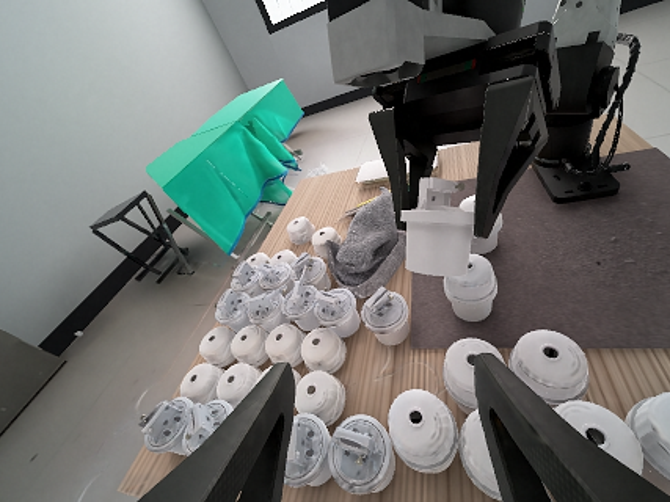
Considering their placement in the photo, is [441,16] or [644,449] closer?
[441,16]

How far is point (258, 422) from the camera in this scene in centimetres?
7.2

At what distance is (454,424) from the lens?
0.655 feet

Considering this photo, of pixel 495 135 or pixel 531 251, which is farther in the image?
pixel 531 251

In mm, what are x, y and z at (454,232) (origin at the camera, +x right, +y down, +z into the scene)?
(70, -10, 163)

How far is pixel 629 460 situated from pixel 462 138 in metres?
0.213

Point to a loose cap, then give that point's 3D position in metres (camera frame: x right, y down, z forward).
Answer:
(212, 353), at (-0.147, 0.126, 0.360)

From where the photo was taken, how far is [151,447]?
28.6 centimetres

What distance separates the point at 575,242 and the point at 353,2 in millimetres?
345

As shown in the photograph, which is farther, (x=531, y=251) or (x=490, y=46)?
(x=531, y=251)

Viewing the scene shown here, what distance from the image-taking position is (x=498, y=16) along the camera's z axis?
0.154 m

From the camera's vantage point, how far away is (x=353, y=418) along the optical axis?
233 millimetres

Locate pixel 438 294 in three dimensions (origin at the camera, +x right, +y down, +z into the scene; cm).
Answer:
(12.3, 5.1, 32.8)

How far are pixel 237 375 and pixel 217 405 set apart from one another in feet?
0.108

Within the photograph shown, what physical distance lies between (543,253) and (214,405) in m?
0.390

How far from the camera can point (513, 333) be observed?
265mm

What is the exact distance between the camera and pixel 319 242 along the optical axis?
44.2 centimetres

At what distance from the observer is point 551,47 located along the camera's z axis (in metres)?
0.131
